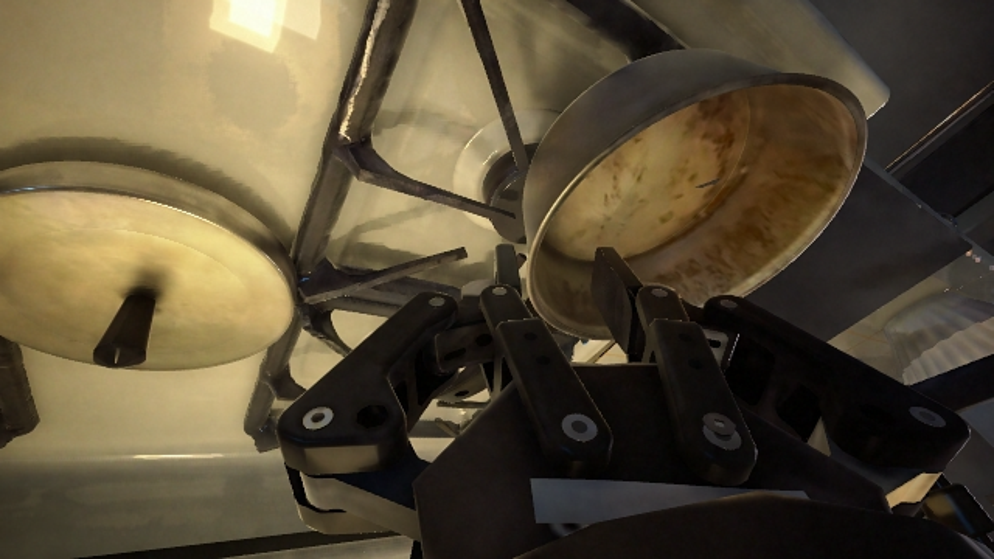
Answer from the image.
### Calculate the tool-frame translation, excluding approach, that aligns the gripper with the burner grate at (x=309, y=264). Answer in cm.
Left by 13.7 centimeters; down by 3.9 centimeters.

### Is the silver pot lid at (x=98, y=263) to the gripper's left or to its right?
Left.

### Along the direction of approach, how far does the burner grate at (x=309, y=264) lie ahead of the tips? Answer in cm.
Approx. 9.0 centimeters.

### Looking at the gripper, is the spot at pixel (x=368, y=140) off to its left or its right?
Left.

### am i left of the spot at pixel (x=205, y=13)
No.

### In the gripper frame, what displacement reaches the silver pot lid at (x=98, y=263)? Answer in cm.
Left by 21.6 centimeters; down by 1.3 centimeters; forward by 4.0 centimeters.

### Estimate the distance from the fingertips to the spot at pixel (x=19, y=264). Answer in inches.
Approx. 9.7 inches.

